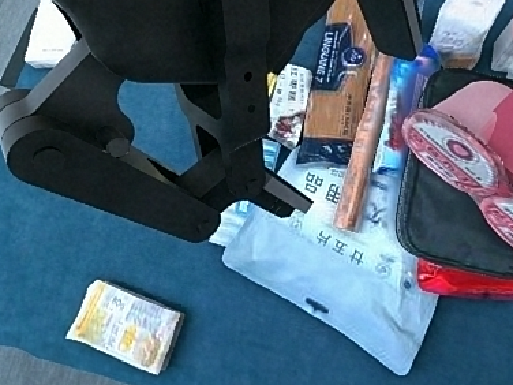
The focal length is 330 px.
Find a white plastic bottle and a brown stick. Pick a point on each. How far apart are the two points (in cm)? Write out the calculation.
White plastic bottle: pixel (468, 12), depth ≈ 36.6 cm
Brown stick: pixel (371, 131), depth ≈ 39.4 cm
Difference across the image ≈ 16.2 cm
Depth difference = 39.4 - 36.6 = 2.8 cm
Distance = √(difference across the image² + depth difference²) = √(16.2² + 2.8²) = 16.4 cm
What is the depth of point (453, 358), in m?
0.355
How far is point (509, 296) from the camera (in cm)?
35.8
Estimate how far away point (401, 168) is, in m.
0.399
